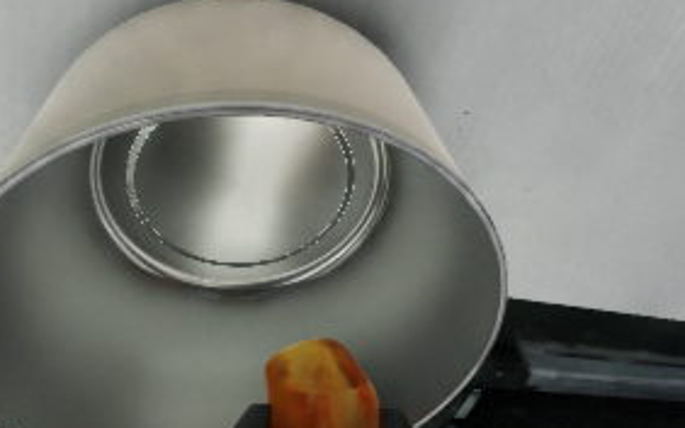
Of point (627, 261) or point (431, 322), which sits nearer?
point (431, 322)

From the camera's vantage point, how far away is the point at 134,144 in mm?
145

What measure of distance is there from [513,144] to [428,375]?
80 millimetres

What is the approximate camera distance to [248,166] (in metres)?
0.155

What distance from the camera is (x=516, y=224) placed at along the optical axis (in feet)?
0.661

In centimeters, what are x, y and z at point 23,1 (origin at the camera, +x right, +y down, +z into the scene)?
(-7.9, -5.3, 12.5)

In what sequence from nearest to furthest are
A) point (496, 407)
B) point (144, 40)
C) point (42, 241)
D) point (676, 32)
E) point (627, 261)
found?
point (144, 40)
point (42, 241)
point (676, 32)
point (627, 261)
point (496, 407)

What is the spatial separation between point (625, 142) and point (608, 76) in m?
0.030

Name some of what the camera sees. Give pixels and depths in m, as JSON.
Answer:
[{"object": "metal bowl", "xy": [161, 329], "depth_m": 0.169}]

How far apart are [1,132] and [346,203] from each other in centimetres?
10.2

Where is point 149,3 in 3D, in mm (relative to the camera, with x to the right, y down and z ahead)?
(-50, -54, 130)

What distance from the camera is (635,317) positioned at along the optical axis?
27.5 cm

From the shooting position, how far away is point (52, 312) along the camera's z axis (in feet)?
0.456

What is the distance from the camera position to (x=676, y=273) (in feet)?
0.774

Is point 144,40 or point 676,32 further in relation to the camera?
point 676,32

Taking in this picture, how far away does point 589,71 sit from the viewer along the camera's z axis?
16.4 centimetres

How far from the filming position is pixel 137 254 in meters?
0.170

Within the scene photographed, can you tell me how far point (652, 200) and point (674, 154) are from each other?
0.069 feet
